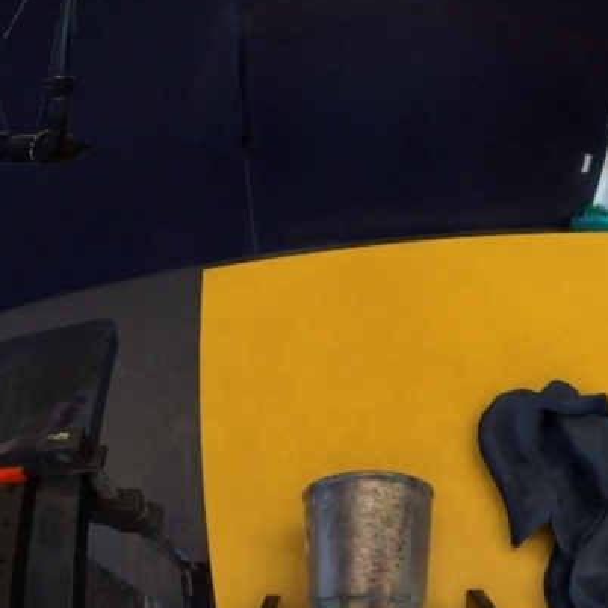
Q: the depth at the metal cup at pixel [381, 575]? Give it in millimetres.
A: 130
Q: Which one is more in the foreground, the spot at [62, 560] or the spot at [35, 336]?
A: spot at [62, 560]
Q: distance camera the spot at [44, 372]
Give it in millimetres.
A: 323
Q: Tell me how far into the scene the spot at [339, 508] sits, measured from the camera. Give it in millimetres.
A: 153
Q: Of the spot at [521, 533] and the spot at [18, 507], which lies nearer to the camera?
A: spot at [521, 533]
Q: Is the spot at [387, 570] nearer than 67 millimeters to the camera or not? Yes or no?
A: no
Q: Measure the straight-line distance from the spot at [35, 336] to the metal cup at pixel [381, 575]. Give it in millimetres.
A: 398
